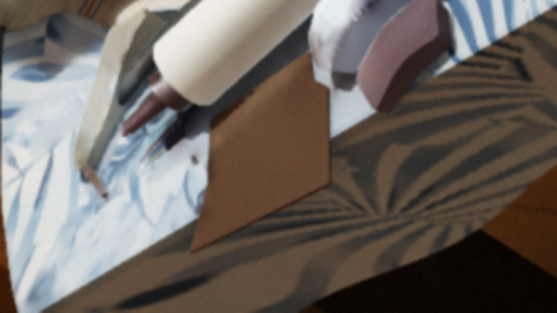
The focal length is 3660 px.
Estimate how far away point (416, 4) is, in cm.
250.4
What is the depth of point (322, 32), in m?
2.547
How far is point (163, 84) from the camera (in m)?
2.625
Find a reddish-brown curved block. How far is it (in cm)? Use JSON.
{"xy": [402, 51], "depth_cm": 249.0}
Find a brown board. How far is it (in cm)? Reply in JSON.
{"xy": [257, 163], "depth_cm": 257.1}
